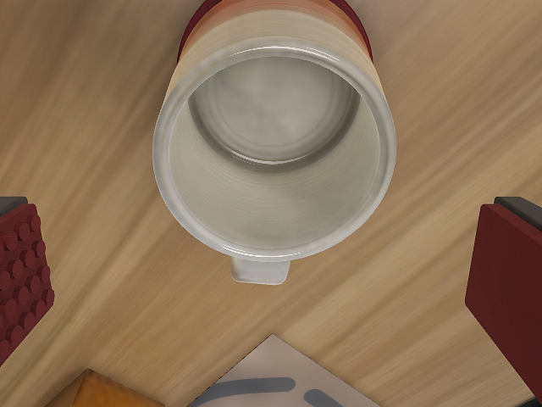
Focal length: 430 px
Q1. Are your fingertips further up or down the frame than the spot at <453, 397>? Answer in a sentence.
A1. In the frame, the fingertips appear further up.

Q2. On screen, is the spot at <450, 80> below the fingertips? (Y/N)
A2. N.

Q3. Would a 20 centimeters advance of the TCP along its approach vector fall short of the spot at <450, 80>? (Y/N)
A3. N.

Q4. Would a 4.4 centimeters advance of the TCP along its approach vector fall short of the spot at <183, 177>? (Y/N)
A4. Y.

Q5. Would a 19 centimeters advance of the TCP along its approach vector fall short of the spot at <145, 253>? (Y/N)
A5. N.

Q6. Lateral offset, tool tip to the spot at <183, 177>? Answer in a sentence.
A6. To line the gripper up with the spot at <183, 177>, it needs to move 2.8 centimeters to the left.

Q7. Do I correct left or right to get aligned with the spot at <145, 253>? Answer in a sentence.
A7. Measured against the claw, the spot at <145, 253> lies left.

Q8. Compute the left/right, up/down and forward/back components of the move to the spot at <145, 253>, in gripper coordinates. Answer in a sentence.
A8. The TCP reaches the spot at <145, 253> after a tool-frame translation of 7.1 centimeters to the left, 7.4 centimeters down and 14.1 centimeters forward.

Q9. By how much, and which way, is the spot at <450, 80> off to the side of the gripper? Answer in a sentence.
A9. The arm's lateral step to align the jaws with the spot at <450, 80> is 8.4 centimeters to the right.

